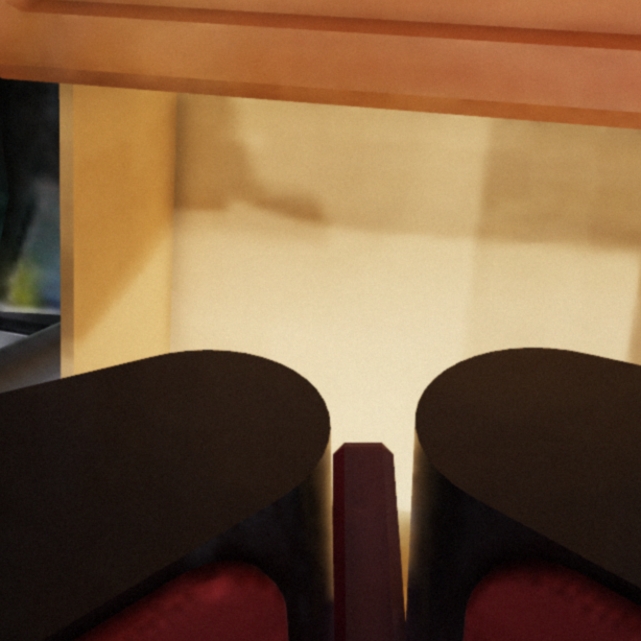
What depth would a depth sensor at the camera report for the point at column 504, row 123 (inches)? No need to be exact.
7
Depth difference? the point at column 632, row 328 vs. the point at column 113, row 468. Answer in inches. No need to be exact.
4
What depth does the camera see the point at column 497, row 33 at (inches)? No need to be exact.
4
From the viewpoint of this shot, is the point at column 271, row 251 under 9.2 inches away?
Yes
